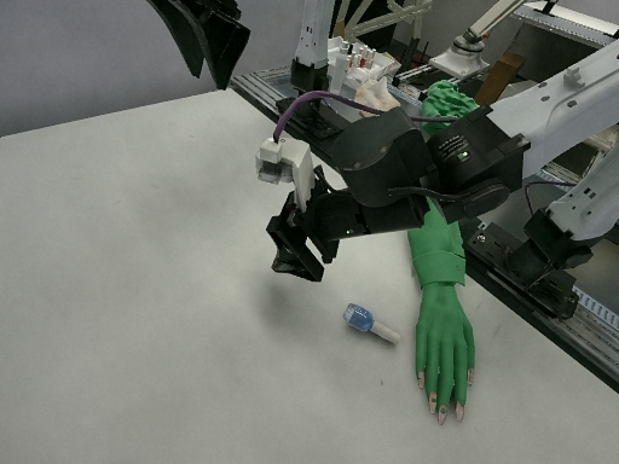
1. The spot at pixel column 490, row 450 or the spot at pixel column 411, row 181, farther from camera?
spot at pixel column 490, row 450
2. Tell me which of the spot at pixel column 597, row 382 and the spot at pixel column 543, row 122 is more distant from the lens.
spot at pixel column 597, row 382
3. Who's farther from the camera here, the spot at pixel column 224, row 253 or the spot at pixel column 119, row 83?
spot at pixel column 119, row 83
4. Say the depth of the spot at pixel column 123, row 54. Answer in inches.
25.7
